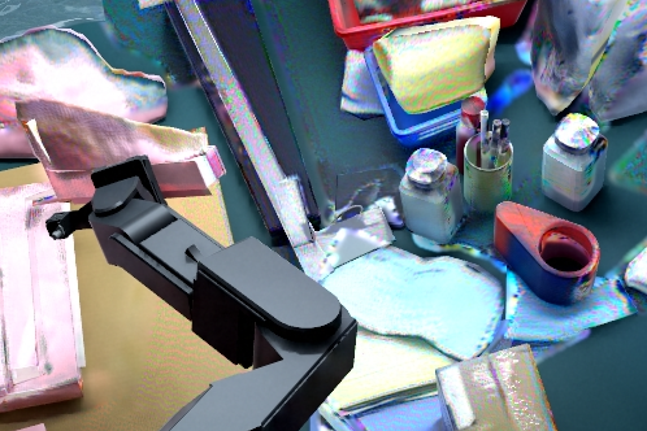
the pale yellow block near (464, 59) → the long flat black case near (248, 72) length: 0.32 meters
width of the pale yellow block: 0.15 meters
